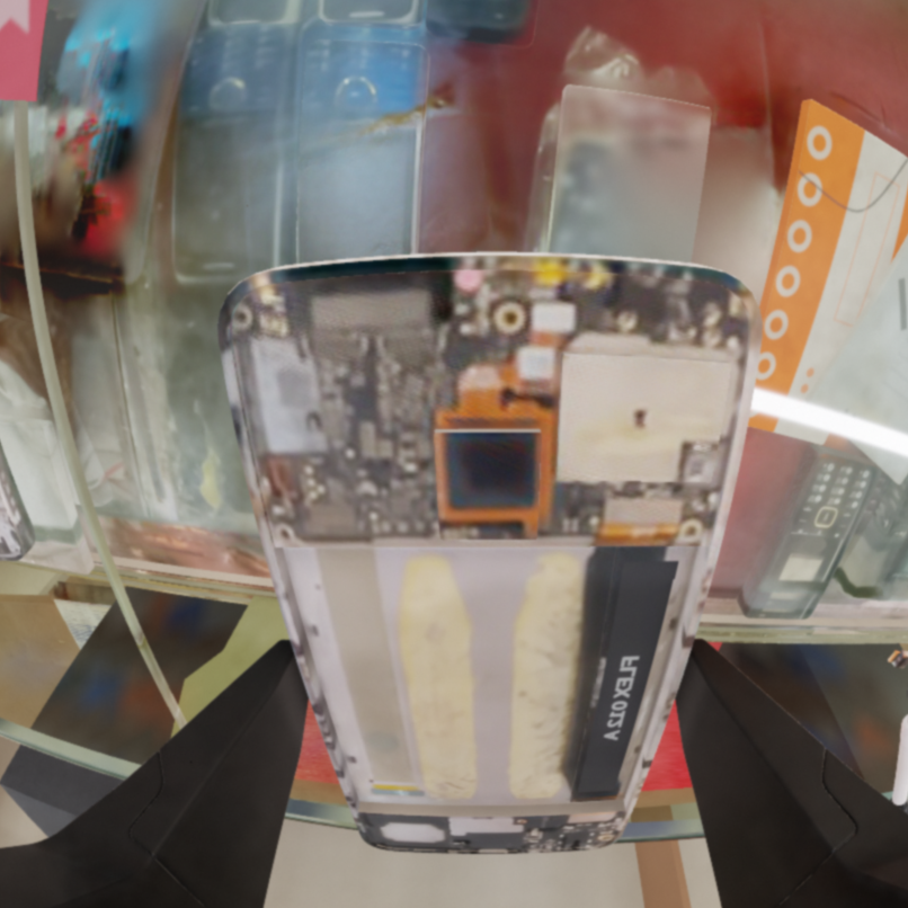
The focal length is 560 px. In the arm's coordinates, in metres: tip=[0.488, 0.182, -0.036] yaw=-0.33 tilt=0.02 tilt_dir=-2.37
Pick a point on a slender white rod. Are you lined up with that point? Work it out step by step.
Slender white rod: at (904, 780)
Going straight down, the gripper lands at: (486, 562)
Error right in the image ≈ 0.186 m
Error up in the image ≈ -0.117 m
Image right, in the arm's axes = (cos(yaw), sin(yaw)) = (cos(-0.33), sin(-0.33)) = (0.946, -0.324)
Image up, in the arm's axes = (-sin(yaw), cos(yaw)) = (0.324, 0.946)
Move = error right × image right + error up × image up = 0.186 × (0.946, -0.324) + (-0.117) × (0.324, 0.946) = (0.138, -0.171) m
Target = tip + move = (0.488, 0.182) + (0.138, -0.171) = (0.626, 0.011) m
Length of the move = √(0.138² + (-0.171)²) = 0.220 m
Lined up (within 0.02 m)? 0.220 ≥ 0.02, so no
